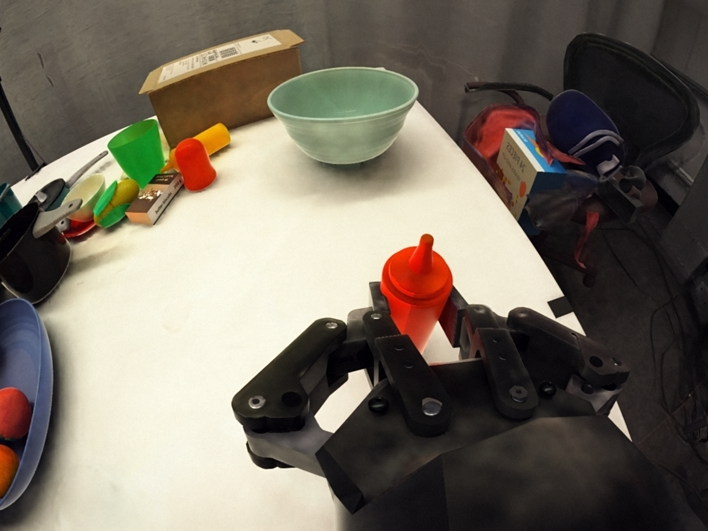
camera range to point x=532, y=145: 601 mm
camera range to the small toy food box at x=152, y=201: 324 mm
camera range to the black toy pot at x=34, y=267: 237 mm
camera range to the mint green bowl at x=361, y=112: 394 mm
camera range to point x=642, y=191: 646 mm
